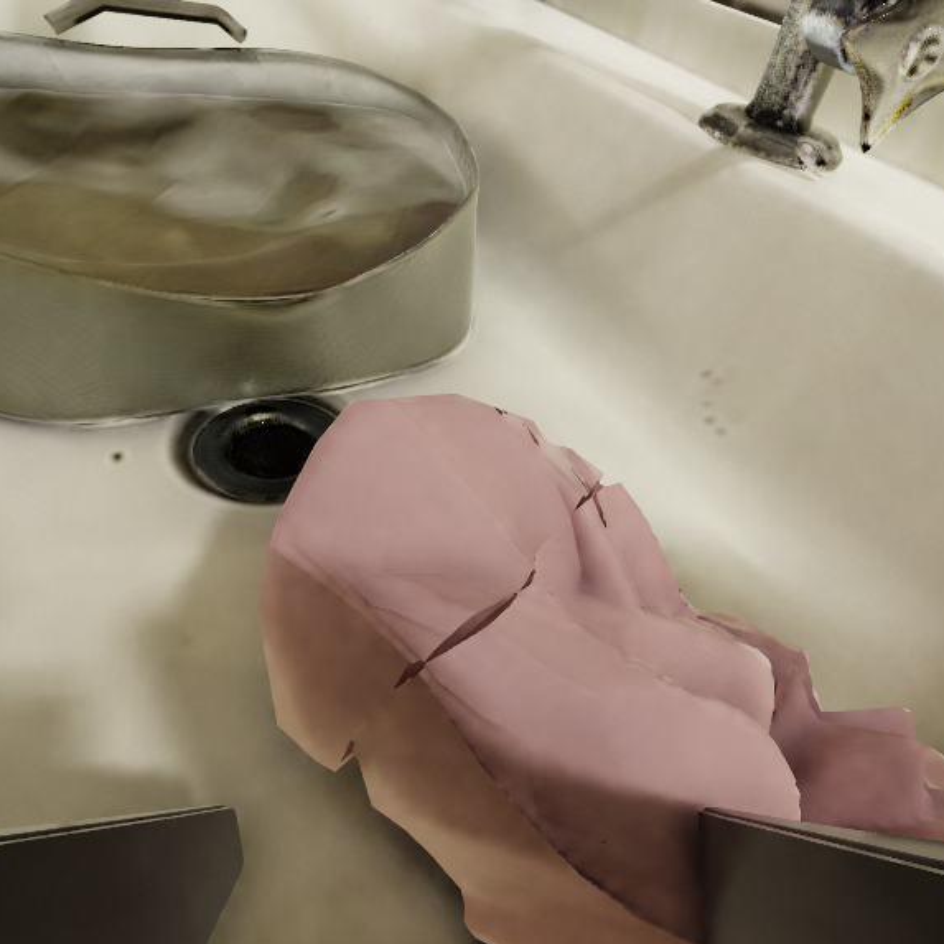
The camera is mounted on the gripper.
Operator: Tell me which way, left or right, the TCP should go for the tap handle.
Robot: right
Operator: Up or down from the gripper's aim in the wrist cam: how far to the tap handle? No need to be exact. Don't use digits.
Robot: fifteen centimetres up
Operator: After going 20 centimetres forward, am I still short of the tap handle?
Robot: no
